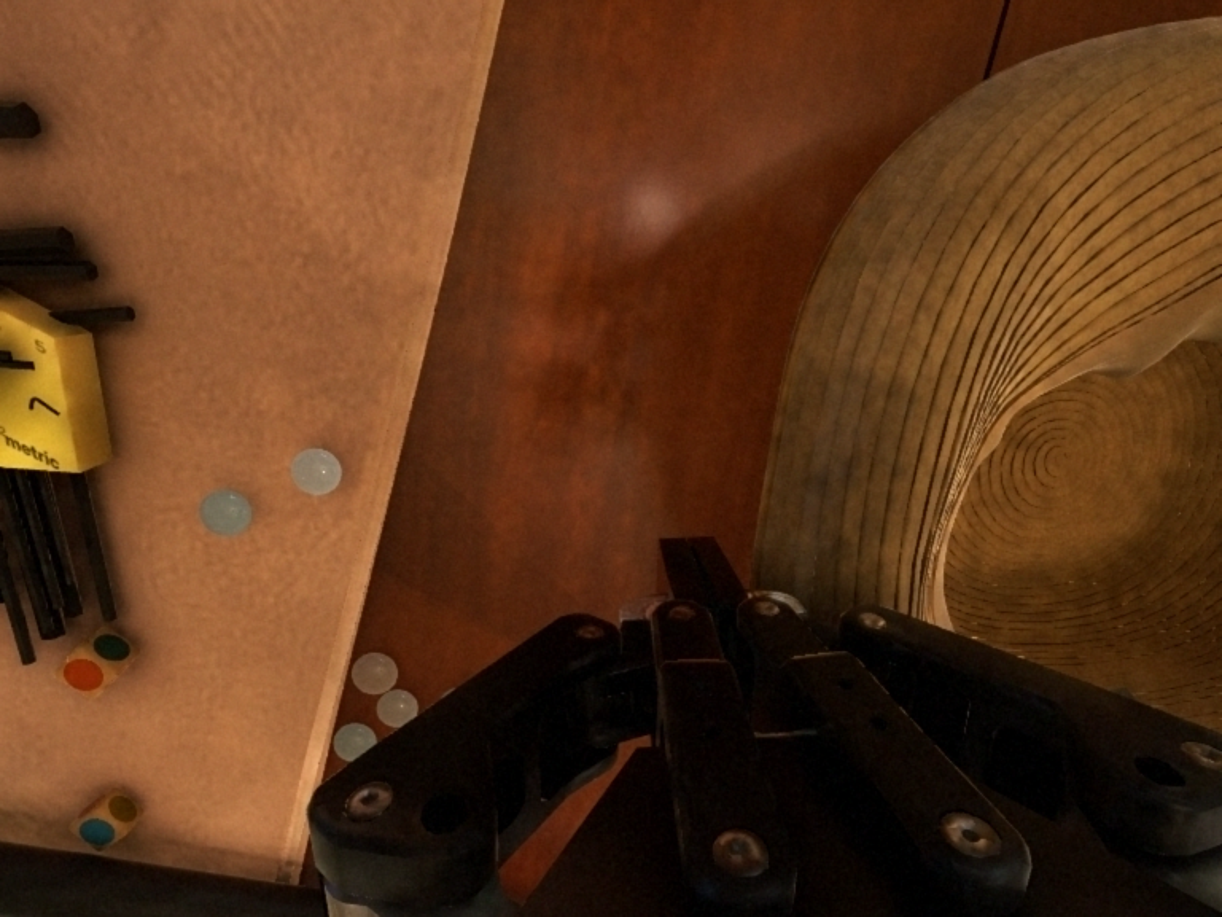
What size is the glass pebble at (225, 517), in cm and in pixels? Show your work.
Real span: about 1.8 cm
Opposite edges: (225, 490), (225, 536)
Span in pixels = 536 - 490 = 46 px
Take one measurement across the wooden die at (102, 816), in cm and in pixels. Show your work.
Real span: about 2.0 cm
Opposite edges: (90, 803), (123, 837)
Span in pixels = sqrt((123 - 90)^2 + (837 - 803)^2) = 47 px
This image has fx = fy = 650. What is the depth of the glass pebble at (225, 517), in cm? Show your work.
Depth = focal length * real span / span in pixels = 650 * 1.8 / 46 = 25.4 cm
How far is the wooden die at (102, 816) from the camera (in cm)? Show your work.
Depth = focal length * real span / span in pixels = 650 * 2.0 / 47 = 27.7 cm
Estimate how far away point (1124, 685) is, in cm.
24.7
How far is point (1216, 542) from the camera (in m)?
0.273
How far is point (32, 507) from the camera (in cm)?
23.4
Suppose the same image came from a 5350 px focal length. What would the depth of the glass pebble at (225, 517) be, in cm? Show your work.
Depth = focal length * real span / span in pixels = 5350 * 1.8 / 46 = 209.3 cm
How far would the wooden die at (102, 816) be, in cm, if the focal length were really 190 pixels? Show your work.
Depth = focal length * real span / span in pixels = 190 * 2.0 / 47 = 8.1 cm
